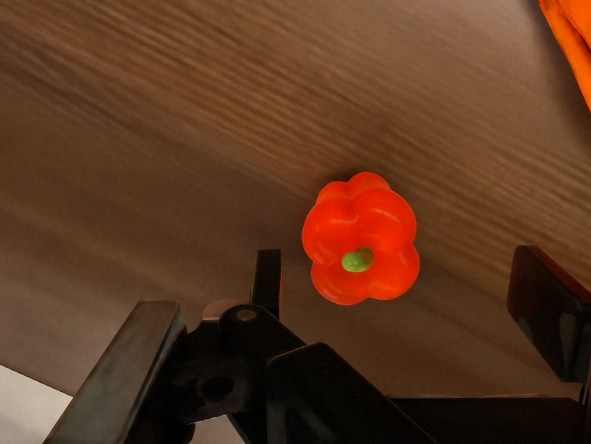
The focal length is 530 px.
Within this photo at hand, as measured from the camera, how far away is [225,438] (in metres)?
0.30

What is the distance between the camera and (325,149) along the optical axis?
0.25 m

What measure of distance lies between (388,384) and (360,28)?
7.25 inches

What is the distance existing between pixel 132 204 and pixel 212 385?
173 mm

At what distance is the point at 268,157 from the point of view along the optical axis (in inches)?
9.88

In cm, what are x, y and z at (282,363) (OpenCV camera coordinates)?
(-0.2, 2.5, 9.4)

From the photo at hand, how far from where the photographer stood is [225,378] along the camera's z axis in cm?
10.4

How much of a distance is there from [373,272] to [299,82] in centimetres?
9.2

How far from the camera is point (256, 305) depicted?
0.12m

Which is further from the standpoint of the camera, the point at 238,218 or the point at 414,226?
the point at 238,218

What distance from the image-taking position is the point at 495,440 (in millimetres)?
85

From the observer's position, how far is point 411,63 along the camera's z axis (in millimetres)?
237

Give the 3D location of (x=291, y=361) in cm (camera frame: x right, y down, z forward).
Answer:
(-0.1, 2.5, 9.4)

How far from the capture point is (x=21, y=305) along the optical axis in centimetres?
27.6

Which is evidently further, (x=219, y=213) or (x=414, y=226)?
(x=219, y=213)

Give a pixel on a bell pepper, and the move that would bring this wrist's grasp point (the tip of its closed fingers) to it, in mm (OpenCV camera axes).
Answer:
(366, 228), offset (-3, -11, 36)

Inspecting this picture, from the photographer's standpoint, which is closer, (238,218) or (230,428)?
(238,218)

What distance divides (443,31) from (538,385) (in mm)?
194
